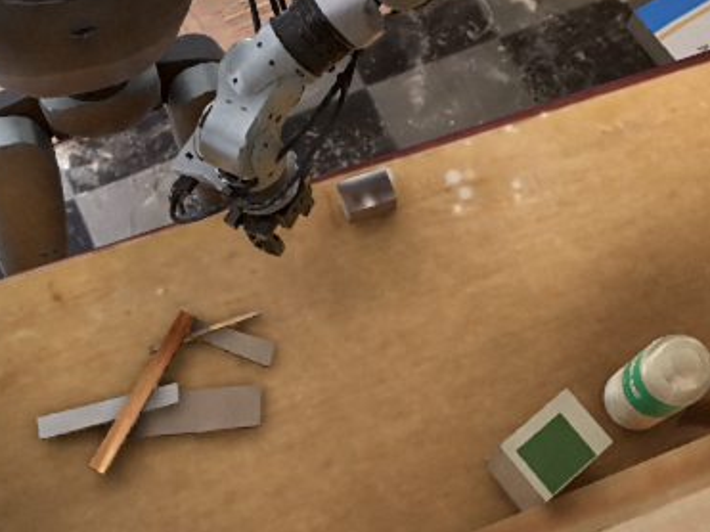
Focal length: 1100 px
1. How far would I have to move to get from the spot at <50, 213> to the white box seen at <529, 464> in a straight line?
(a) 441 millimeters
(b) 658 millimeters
(b) 658 millimeters
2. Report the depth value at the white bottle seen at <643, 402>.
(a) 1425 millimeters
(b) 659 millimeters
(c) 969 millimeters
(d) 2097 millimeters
(c) 969 millimeters
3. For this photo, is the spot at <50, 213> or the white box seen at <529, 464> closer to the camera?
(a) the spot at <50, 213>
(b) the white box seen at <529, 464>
(b) the white box seen at <529, 464>
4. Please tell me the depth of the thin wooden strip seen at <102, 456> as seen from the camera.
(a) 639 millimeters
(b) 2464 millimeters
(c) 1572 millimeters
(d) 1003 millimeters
(d) 1003 millimeters
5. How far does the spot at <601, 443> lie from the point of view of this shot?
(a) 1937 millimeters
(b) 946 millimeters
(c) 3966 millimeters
(b) 946 millimeters
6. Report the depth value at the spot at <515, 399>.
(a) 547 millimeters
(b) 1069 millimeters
(b) 1069 millimeters
